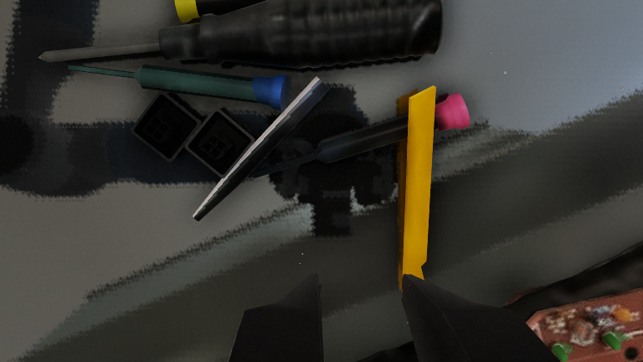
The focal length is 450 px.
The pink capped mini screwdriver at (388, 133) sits 5.6 inches from the camera.
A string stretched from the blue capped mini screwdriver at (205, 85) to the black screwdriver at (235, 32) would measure 0.8 inches.
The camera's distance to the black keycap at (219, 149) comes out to 5.5 inches.
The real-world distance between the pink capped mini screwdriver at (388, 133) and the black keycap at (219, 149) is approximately 2.1 inches.
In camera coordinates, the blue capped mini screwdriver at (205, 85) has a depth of 5.5 inches.
